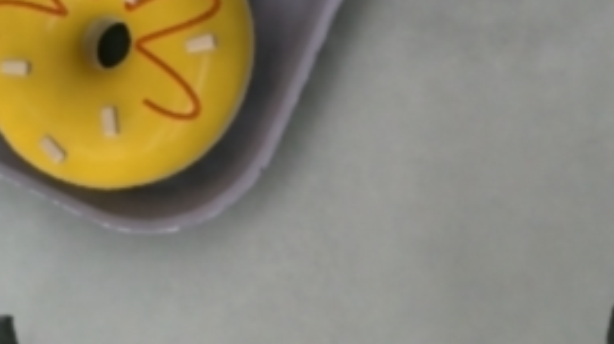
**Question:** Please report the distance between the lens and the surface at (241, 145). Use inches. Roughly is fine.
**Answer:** Around 11 inches.

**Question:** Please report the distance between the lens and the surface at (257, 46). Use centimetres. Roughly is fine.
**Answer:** Around 27 centimetres.

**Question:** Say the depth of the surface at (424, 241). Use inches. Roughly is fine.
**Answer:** Around 10 inches.

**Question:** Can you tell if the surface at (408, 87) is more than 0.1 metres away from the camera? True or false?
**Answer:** True.

